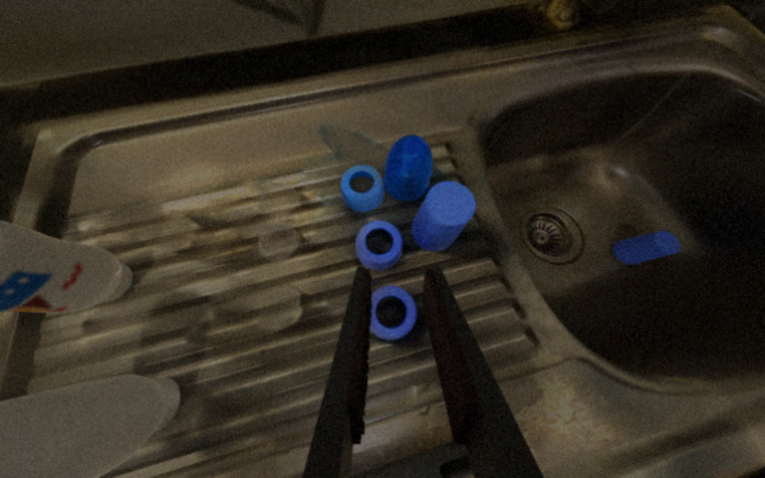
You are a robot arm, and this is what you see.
- wrist camera vertical offset from the gripper axis to the white printed bottle at pixel 47,286
Answer in inches. A rough figure will do.
- down by 1 inch
- In a straight line, how far is the clear nipple at pixel 279,240 from the fingertips? Answer in inches. A rough figure will do.
- 5 inches
- In the tool frame, what's the up/down move from the current aim to the blue translucent dome cap at pixel 412,151? Answer in inches. A rough figure will do.
- up by 2 inches
- Tell me the horizontal and vertical moves to align the end effector with the point at 476,184. Answer in inches. A rough figure will do.
- right by 4 inches; up by 0 inches
- Measured only along the gripper's pointing direction, how far away from the fingertips is the tall blue cap at pixel 440,205? Answer in inches. A rough figure will do.
- 3 inches
